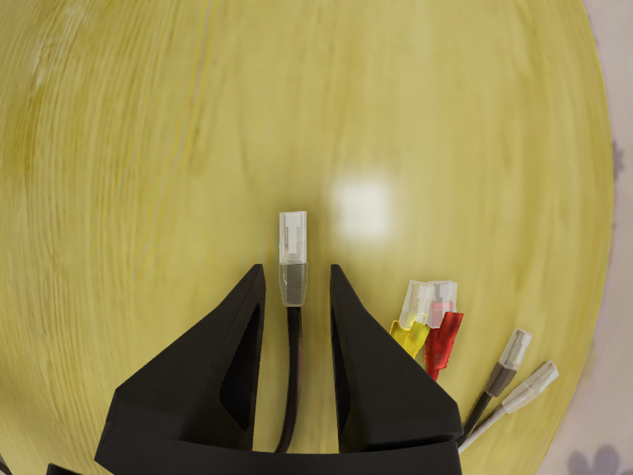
Q1. Please tell me the depth of the spot at pixel (x=192, y=362) as seen from the camera. Round it. Reply in plain English.
A1. 6 cm from the camera.

Q2. is the spot at pixel (x=335, y=354) behind the light grey network cable at (x=485, y=424) depth-wise
A2. No

Q3. I want to know how far the black network cable at (x=285, y=444) is from the camera. Round it. Reply in plain English.
A3. About 14 cm from the camera.

Q4. What distance separates the spot at pixel (x=298, y=346) from the camera? Round it. Reply in plain English.
A4. I'd say 13 cm.

Q5. nearer the camera? the spot at pixel (x=386, y=355) or the spot at pixel (x=254, y=291)
Reply in plain English.
A5. The spot at pixel (x=386, y=355), by the look of it.

